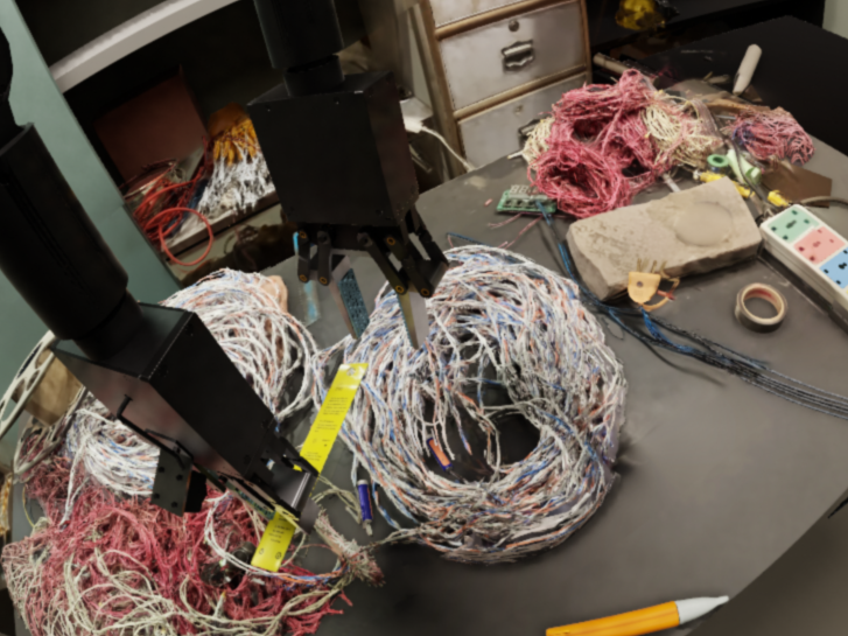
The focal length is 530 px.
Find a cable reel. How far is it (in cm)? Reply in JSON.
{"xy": [40, 395], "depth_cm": 52.0}
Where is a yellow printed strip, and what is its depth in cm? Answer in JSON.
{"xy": [336, 432], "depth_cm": 40.5}
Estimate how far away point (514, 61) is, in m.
1.060
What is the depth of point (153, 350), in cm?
20.4
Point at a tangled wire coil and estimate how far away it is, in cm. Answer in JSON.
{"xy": [570, 410], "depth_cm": 45.5}
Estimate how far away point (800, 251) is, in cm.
52.9
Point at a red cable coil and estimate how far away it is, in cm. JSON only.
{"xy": [162, 197], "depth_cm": 100.8}
